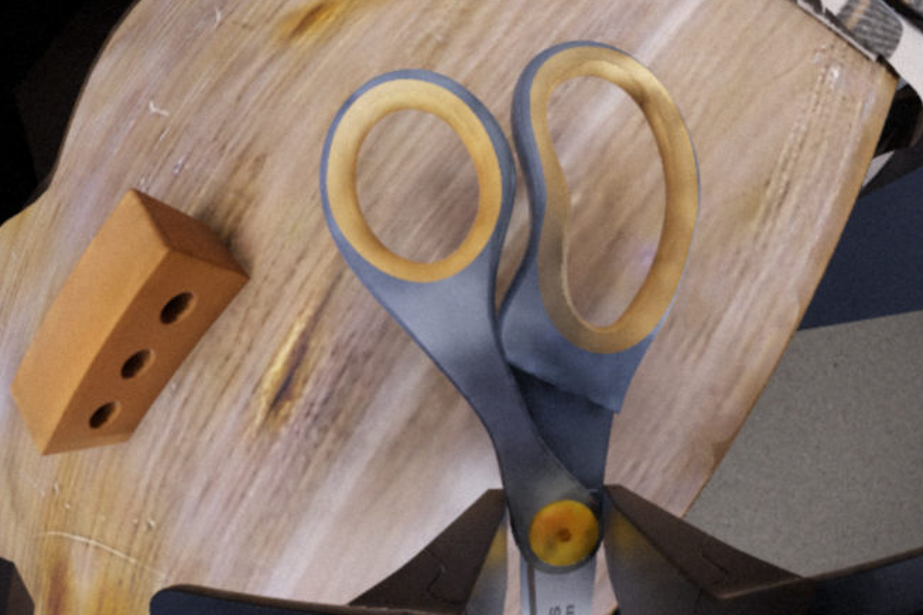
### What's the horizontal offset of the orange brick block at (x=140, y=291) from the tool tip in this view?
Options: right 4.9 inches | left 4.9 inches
left 4.9 inches

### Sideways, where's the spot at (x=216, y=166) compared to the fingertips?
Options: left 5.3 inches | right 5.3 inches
left 5.3 inches

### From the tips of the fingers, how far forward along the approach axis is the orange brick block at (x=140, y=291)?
1.1 inches

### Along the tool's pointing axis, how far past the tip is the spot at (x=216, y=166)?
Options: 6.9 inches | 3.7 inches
3.7 inches

